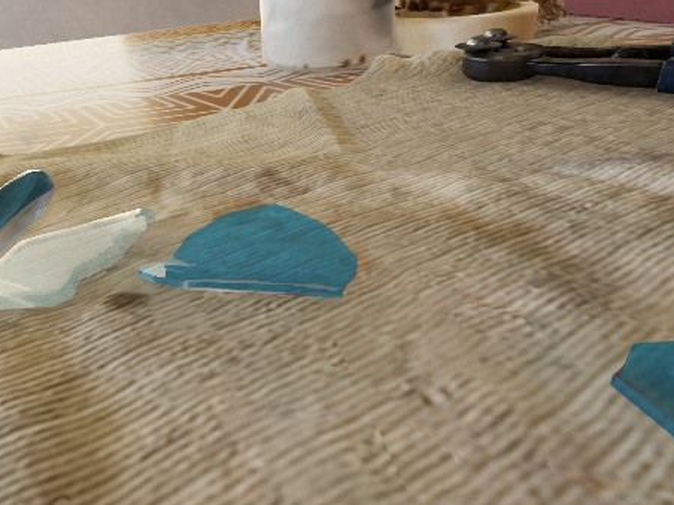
* **camera distance the blue glass shard seen at (297, 253) minus point (573, 374):** 21 millimeters.
* **point (534, 358) depth (from camera):** 109 millimeters.
* **the blue glass shard seen at (297, 253) / point (442, 309) distance:** 33 millimeters.
* **point (354, 48) depth from viewpoint:** 342 millimeters.
* **point (176, 309) observed depth:** 111 millimeters.
